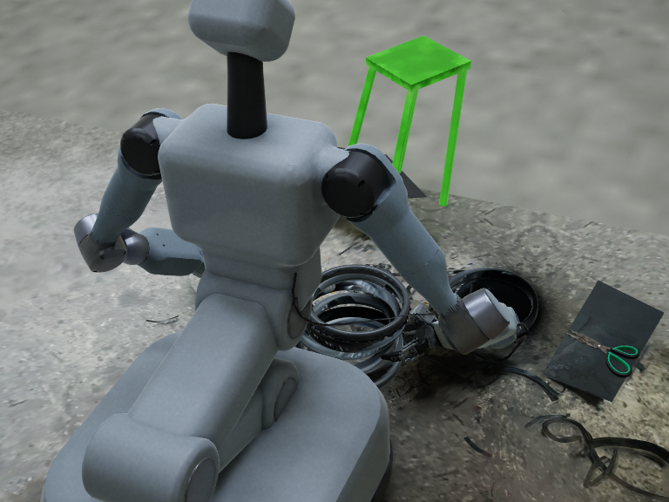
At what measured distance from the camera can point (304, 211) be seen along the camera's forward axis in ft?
5.677

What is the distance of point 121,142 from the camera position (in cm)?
186.1

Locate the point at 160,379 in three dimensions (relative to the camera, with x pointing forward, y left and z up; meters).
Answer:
(1.779, 0.312, -0.231)

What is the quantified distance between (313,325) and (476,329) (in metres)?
0.589

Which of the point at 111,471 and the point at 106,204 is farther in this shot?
the point at 106,204

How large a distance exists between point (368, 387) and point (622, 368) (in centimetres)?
71.2

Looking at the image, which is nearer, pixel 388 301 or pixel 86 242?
pixel 86 242

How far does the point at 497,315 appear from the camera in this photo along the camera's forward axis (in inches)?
70.86

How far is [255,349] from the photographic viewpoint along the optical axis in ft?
6.004

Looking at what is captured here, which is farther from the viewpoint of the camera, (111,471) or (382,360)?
(382,360)

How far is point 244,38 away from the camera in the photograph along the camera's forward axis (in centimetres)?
160.9

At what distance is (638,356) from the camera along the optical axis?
238.6cm

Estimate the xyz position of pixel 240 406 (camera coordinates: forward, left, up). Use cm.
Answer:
(180.5, 17.1, -28.4)

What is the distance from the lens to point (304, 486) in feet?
5.951

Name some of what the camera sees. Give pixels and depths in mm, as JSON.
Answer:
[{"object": "dark grey mat", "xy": [604, 313], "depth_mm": 2524}, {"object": "dark grey ring", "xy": [351, 338], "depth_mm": 2252}]

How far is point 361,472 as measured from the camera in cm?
189.2

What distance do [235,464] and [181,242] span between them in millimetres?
644

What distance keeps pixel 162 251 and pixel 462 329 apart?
77.4cm
